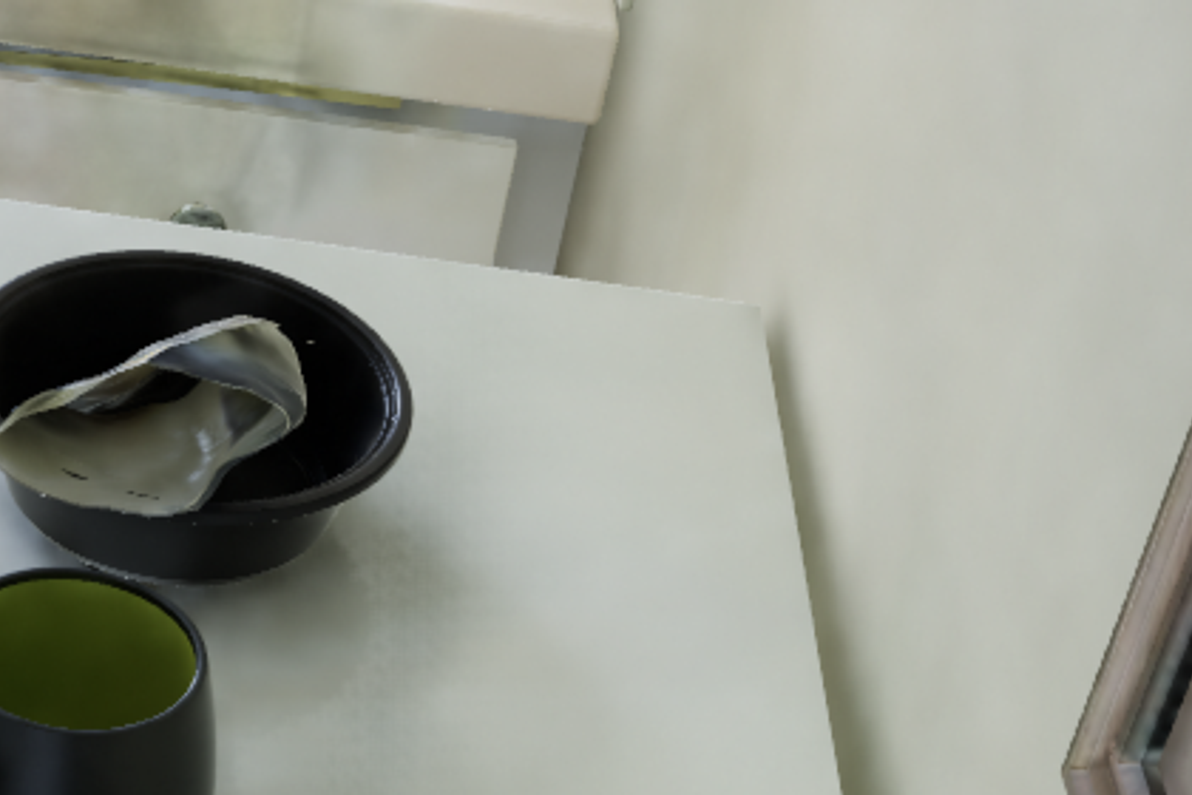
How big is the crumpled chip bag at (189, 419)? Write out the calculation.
True span ≈ 11.0 cm
Opposite edges: (31, 489), (300, 371)
Apparent span = √((300 - 31)² + (489 - 371)²) = 294 px
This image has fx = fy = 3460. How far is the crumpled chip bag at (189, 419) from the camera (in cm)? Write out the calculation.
Depth = focal length × true span / apparent span = 3460 × 11.0 / 294 = 129.5 cm
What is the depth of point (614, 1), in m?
2.07
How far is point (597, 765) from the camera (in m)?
1.30
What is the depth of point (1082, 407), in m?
1.13
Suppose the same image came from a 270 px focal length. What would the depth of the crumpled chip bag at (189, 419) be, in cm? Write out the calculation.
Depth = focal length × true span / apparent span = 270 × 11.0 / 294 = 10.1 cm
